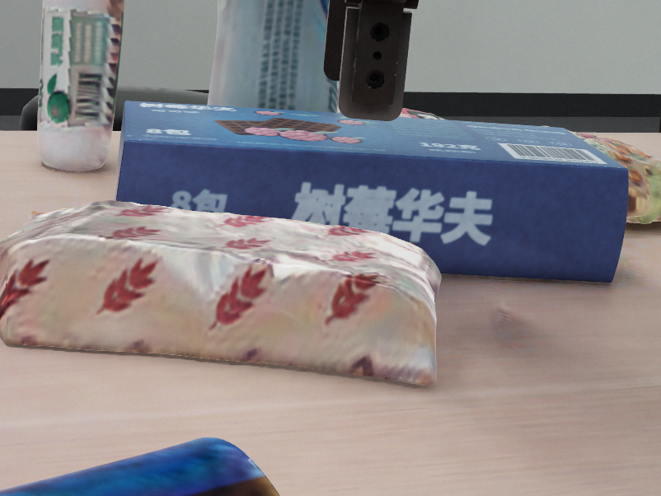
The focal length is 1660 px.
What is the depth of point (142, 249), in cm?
56.8
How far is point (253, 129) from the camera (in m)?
0.714
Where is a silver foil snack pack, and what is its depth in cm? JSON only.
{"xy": [290, 267], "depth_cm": 56.3}
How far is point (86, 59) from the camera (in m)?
0.831
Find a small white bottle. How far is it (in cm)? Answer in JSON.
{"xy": [70, 92], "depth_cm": 83.4}
